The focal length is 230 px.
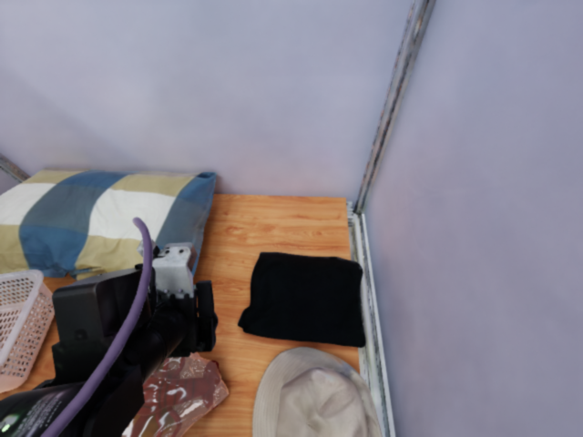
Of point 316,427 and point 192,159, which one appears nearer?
point 316,427

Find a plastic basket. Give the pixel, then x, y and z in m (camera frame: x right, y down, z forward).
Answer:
(6, 378), at (-0.563, 0.316, 0.452)

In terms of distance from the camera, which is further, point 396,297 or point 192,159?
point 192,159

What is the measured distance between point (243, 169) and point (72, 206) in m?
0.469

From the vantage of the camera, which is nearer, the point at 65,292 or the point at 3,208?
the point at 65,292

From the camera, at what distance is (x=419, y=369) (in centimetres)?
37.4

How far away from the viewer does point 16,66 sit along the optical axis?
0.529m

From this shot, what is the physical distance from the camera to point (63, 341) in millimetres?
192

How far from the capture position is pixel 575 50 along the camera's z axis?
0.549 feet

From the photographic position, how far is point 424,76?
0.401 meters

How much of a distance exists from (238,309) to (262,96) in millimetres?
520

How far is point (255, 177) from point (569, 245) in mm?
682

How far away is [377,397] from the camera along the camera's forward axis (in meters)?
0.491

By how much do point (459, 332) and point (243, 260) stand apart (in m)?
0.509

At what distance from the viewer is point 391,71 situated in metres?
0.475

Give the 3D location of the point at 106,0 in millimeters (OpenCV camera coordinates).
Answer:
(-343, -404, 422)

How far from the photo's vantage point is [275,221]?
735mm

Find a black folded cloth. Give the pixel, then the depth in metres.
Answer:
(288, 286), 0.595 metres

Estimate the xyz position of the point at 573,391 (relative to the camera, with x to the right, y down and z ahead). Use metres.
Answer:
(0.197, 0.121, 0.160)
